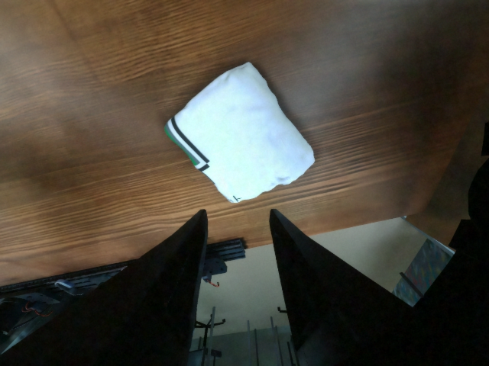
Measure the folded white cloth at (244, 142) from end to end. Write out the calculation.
Physical size: about 17.1 cm
Endpoints: (201, 89), (278, 184)
Size in pixels = sqrt((278 - 201)^2 + (184 - 89)^2) = 122 px
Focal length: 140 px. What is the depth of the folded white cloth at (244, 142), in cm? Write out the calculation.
Depth = focal length * physical size / size in pixels = 140 * 17.1 / 122 = 19.6 cm
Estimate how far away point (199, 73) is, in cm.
18.6
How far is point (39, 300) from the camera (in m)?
0.403
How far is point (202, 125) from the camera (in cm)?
19.0
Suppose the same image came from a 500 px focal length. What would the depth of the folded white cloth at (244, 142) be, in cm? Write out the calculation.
Depth = focal length * physical size / size in pixels = 500 * 17.1 / 122 = 70.1 cm
